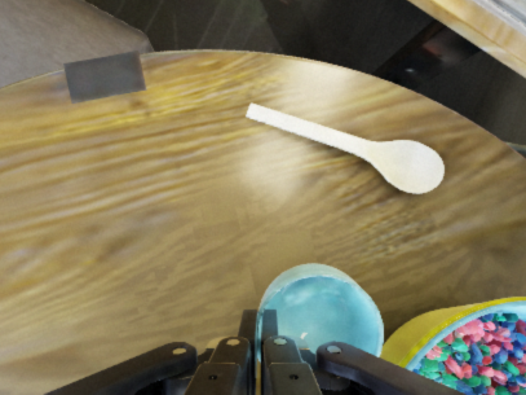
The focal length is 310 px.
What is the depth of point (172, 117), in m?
0.218
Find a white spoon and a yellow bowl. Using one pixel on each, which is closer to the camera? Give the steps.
White spoon: at (419, 172), depth ≈ 22.8 cm
Yellow bowl: at (425, 329), depth ≈ 17.2 cm
Compare the depths: 17.2 < 22.8
Closer: yellow bowl
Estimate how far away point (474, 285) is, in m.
0.234
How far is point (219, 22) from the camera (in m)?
1.272
